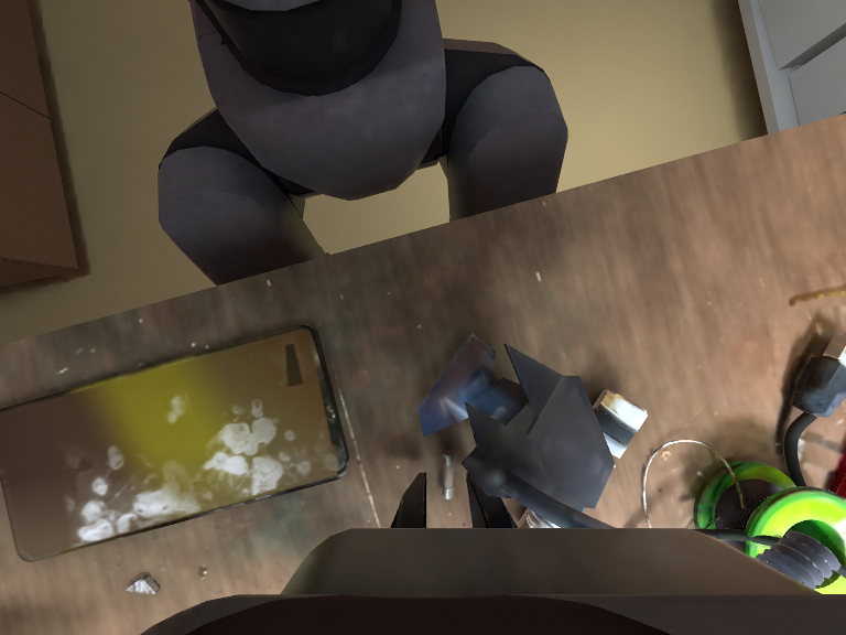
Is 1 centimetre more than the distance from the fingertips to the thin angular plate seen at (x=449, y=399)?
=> No.
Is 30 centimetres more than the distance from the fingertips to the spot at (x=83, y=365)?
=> Yes.
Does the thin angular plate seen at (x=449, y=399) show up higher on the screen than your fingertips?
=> Yes.
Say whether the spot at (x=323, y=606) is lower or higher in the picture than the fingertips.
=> Lower.
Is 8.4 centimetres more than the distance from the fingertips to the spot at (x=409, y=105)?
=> No.
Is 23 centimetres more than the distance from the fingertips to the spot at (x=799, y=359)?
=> Yes.
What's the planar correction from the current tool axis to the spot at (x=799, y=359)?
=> Right: 16.5 centimetres, then up: 4.7 centimetres.
